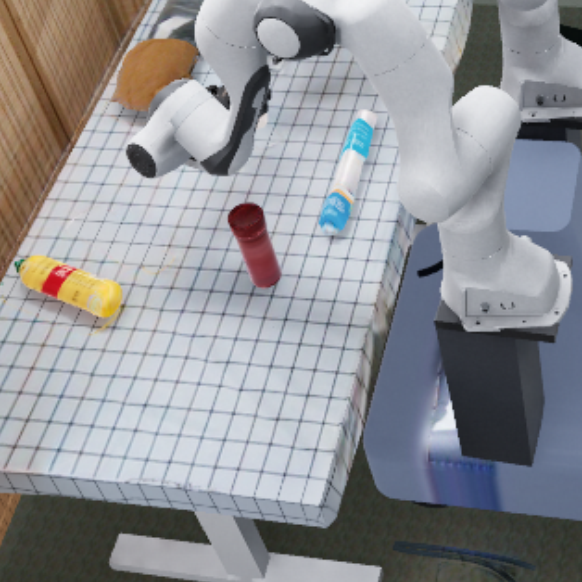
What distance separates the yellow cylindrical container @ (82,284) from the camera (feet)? 7.5 feet
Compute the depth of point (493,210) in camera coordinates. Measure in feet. 6.4 feet
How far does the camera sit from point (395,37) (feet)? 5.8 feet
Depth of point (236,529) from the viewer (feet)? 8.3 feet
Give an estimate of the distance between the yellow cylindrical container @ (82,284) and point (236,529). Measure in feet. 2.0 feet
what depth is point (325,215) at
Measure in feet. 7.6 feet
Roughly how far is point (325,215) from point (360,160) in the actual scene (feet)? 0.5 feet
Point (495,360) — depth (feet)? 7.2 feet
